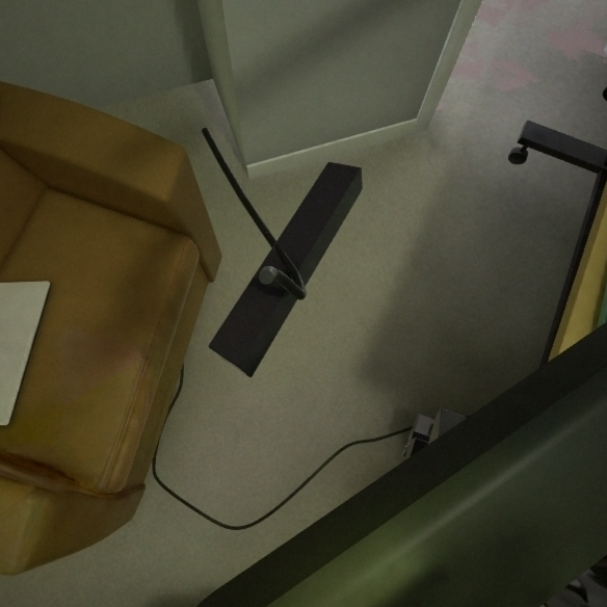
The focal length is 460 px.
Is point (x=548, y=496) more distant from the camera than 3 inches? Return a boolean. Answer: true
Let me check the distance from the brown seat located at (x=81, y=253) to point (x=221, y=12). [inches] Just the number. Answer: 24.6
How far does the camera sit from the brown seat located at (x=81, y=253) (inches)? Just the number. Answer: 41.2
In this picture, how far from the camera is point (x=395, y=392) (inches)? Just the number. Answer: 55.5
